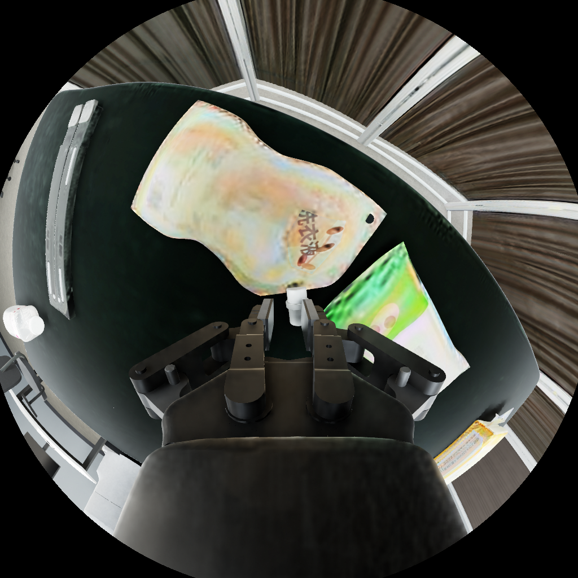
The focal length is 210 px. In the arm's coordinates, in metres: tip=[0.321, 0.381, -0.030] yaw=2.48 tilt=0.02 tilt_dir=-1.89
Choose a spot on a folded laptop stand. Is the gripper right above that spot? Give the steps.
Folded laptop stand: pixel (65, 211)
Going straight down, the gripper lands at: (287, 303)
Offset right in the image: about -0.256 m
Offset up in the image: about 0.106 m
Image right, in the arm's axes = (cos(yaw), sin(yaw)) = (cos(2.48), sin(2.48)) = (-0.789, 0.614)
Image up, in the arm's axes = (-sin(yaw), cos(yaw)) = (-0.614, -0.789)
Move = offset right * image right + offset up * image up = -0.256 * (-0.789, 0.614) + 0.106 * (-0.614, -0.789) = (0.137, -0.241) m
Goal = tip + move = (0.321, 0.381) + (0.137, -0.241) = (0.458, 0.140) m
Distance to move = sqrt(0.137^2 + (-0.241)^2) = 0.277 m
Lined up (within 0.02 m)? 0.277 >= 0.02, so no
